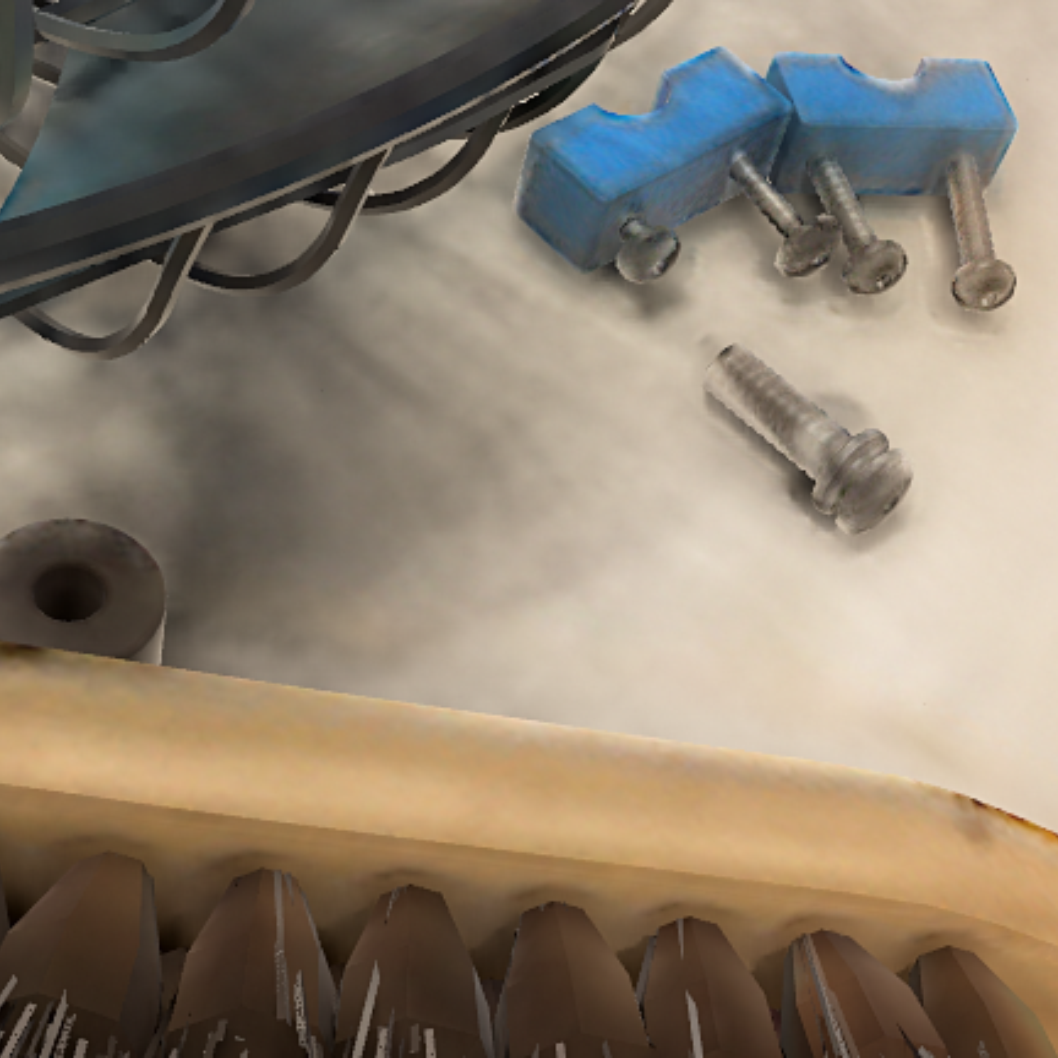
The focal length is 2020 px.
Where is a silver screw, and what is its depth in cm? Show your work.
Location: (750, 393)
Endpoints: (714, 357), (896, 509)
Apparent size = sqrt((896 - 714)^2 + (509 - 357)^2) = 237 px
Real size: about 2.3 cm
Depth = focal length * real size / apparent size = 2020 * 2.3 / 237 = 19.6 cm
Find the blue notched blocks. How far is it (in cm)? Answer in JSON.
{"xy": [917, 153], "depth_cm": 21.6}
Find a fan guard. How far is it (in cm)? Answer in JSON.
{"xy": [417, 99], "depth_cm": 12.8}
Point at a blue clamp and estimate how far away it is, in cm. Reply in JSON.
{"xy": [615, 182], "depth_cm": 19.4}
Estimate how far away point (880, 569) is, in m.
0.19
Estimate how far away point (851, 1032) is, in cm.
11.3
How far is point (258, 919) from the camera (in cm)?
10.8
